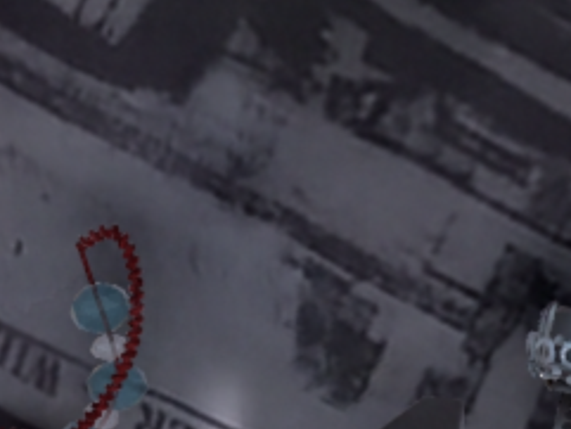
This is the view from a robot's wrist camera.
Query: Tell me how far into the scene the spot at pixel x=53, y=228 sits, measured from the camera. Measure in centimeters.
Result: 15.4 centimeters.
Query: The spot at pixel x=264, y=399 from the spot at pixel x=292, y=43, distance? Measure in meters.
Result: 0.047 meters.
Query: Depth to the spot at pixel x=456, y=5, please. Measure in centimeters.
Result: 13.5 centimeters.
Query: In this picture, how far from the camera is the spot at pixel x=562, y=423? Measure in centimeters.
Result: 13.0 centimeters.
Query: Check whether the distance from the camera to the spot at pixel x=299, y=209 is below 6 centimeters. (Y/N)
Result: N.
